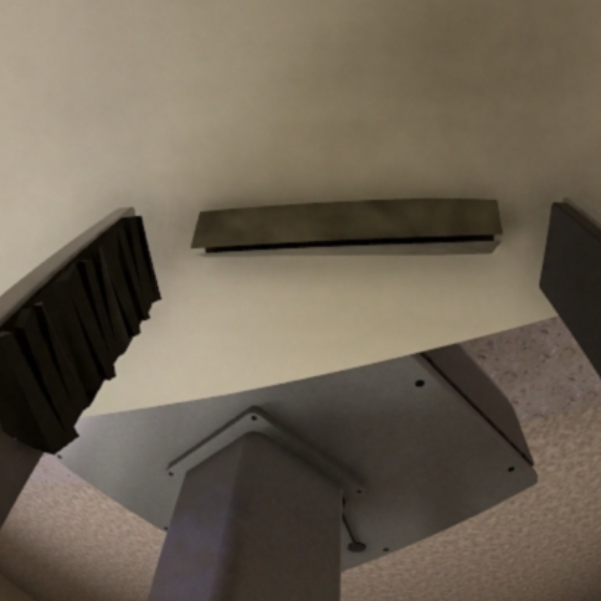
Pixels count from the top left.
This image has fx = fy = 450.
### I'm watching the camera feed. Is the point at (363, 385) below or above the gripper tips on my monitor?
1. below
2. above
1

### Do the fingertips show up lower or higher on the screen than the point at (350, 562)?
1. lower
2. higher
2

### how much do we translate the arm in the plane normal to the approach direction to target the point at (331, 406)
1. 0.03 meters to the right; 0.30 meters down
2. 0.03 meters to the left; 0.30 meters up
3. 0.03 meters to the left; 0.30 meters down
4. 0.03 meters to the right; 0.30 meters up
3

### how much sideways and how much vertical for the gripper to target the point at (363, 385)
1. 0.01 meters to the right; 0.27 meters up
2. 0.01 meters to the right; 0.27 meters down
2

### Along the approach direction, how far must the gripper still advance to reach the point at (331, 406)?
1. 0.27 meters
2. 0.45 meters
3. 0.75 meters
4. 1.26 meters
1

